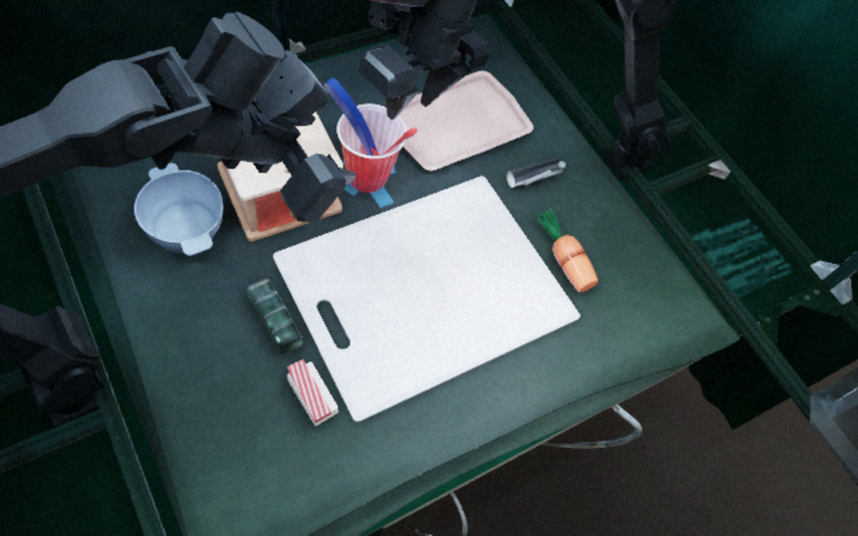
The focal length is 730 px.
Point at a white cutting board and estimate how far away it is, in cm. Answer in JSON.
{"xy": [397, 282], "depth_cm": 105.6}
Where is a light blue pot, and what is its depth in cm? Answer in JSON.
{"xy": [174, 203], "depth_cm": 107.0}
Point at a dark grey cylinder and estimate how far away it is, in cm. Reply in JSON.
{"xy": [557, 166], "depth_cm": 118.1}
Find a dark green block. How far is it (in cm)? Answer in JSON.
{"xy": [278, 318], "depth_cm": 97.3}
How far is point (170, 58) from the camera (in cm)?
62.0
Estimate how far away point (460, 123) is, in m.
1.227
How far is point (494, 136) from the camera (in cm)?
122.3
